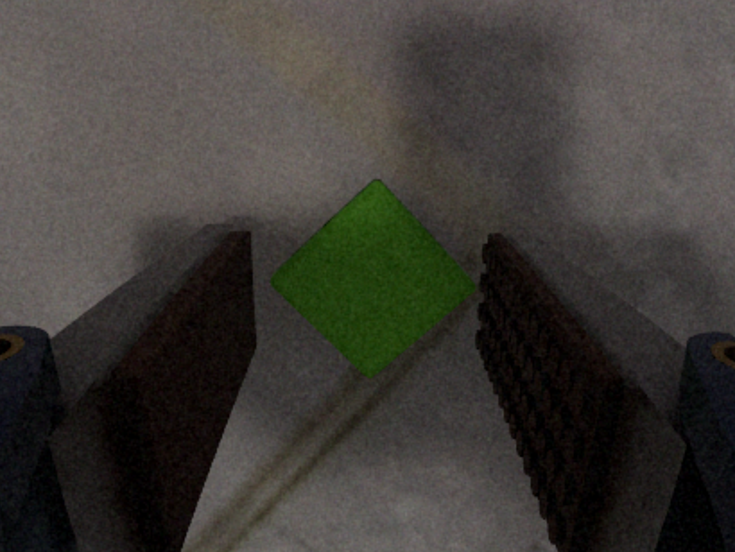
**How far in front of the tool tip does the point at (375, 183) sit along the tool axis, ignoring sideways offset? Tell me briefly.**
The point at (375, 183) is 0.7 centimeters ahead.

**The point at (445, 269) left of the gripper?**
No

**What is the projected distance from the fingertips to the point at (445, 269) along the approach direction? Tell me briefly.**
0.7 centimeters or so.

